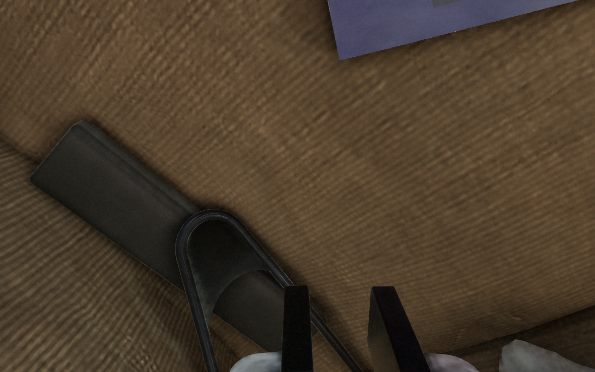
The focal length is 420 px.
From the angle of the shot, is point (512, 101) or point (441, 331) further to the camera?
point (441, 331)

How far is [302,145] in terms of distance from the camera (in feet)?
0.696

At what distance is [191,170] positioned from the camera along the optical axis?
242 millimetres

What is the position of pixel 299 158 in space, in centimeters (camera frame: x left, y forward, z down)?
(-0.1, 21.7, -1.5)

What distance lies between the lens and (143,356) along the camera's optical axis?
0.708ft

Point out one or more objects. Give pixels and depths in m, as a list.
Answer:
- black bent wire [198, 254]: 0.239 m
- dark remote [128, 186]: 0.233 m

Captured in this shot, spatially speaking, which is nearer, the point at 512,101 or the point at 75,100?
the point at 512,101

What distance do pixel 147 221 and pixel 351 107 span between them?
0.135m

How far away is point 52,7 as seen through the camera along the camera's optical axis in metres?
0.202

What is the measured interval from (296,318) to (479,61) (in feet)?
0.451

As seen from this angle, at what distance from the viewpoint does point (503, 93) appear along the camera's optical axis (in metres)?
0.183

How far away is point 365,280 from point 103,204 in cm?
16.1

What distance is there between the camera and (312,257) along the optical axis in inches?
10.08

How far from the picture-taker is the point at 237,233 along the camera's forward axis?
25.4 cm

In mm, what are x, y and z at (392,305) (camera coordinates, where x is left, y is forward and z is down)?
(-26, 114, 33)

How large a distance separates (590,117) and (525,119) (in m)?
0.026

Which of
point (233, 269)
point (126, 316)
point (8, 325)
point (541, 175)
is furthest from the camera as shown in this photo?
point (233, 269)

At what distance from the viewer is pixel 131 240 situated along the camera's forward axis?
247 mm
